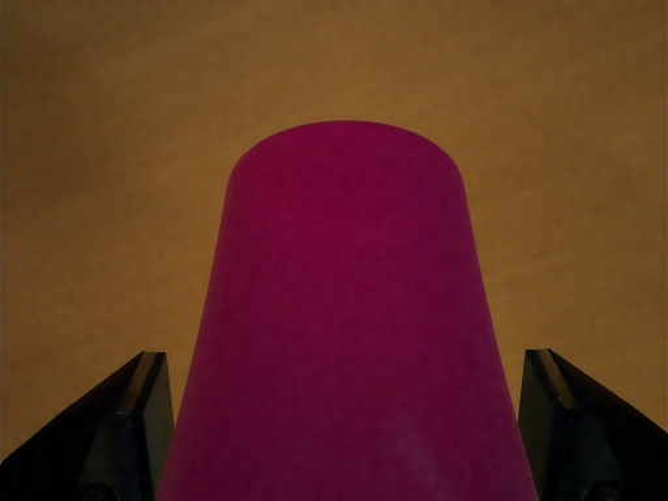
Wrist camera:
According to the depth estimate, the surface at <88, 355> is 30.0 centimeters from the camera.
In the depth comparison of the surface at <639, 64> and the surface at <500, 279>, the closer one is the surface at <639, 64>.
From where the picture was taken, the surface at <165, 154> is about 24.0 centimeters away.
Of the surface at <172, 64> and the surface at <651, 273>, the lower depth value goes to the surface at <172, 64>.
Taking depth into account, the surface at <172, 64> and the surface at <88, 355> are 13.6 centimeters apart.
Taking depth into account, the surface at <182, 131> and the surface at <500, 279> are 12.5 centimeters apart.
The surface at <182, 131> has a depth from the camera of 23.4 centimeters.
